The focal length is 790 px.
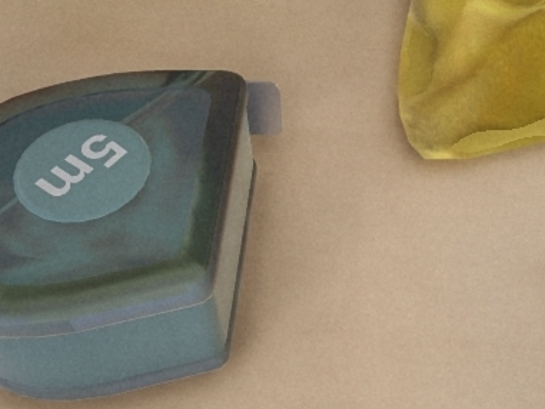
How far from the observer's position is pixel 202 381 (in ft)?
0.696

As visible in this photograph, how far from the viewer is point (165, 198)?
196mm

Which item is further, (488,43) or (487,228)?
(488,43)

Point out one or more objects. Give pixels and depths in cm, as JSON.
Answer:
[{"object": "yellow cloth rag", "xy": [462, 75], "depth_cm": 26.2}, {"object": "tape measure", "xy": [40, 219], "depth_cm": 19.4}]

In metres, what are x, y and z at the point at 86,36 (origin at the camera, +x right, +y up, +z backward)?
(-0.069, 0.063, -0.301)

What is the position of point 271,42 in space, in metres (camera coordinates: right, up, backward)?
(0.000, 0.060, -0.294)

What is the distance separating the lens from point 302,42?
29.3cm

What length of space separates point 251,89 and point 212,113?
1.04 inches

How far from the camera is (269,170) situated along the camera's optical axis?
25.6cm

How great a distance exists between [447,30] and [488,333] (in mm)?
118

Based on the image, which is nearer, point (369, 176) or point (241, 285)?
point (241, 285)

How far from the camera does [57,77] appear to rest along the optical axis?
0.288 meters

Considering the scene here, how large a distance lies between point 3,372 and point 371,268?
0.335 feet

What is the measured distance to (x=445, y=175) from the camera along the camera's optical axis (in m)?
0.250

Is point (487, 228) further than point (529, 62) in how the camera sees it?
No

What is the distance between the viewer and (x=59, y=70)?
0.291 metres

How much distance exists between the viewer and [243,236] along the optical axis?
0.229 metres

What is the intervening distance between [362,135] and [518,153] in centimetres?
5.2
